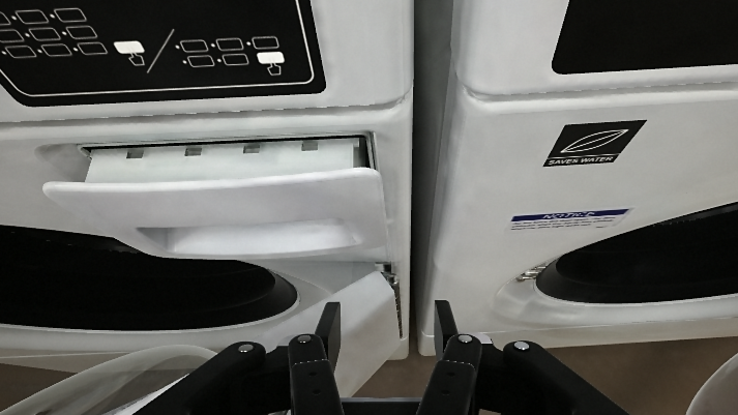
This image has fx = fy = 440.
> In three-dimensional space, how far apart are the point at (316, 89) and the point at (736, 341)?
1166 mm
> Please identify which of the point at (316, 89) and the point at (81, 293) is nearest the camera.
the point at (316, 89)
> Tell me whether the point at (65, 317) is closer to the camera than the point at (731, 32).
no
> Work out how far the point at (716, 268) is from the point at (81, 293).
918 mm
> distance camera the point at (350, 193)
186 mm
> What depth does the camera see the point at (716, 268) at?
620 mm
